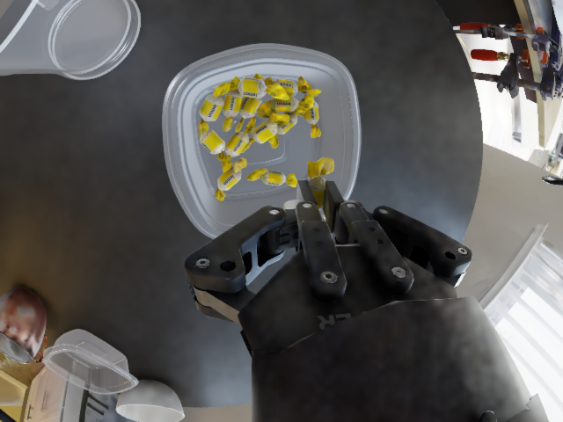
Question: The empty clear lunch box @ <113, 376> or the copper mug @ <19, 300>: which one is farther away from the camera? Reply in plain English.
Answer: In terms of distance to the camera, between the empty clear lunch box @ <113, 376> and the copper mug @ <19, 300> the larger belongs to the empty clear lunch box.

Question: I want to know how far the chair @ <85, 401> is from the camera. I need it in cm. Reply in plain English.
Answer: The camera is separated from the chair @ <85, 401> by 57.1 cm.

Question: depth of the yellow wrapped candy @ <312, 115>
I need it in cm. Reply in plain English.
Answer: In camera coordinates, the yellow wrapped candy @ <312, 115> has a depth of 23.3 cm.

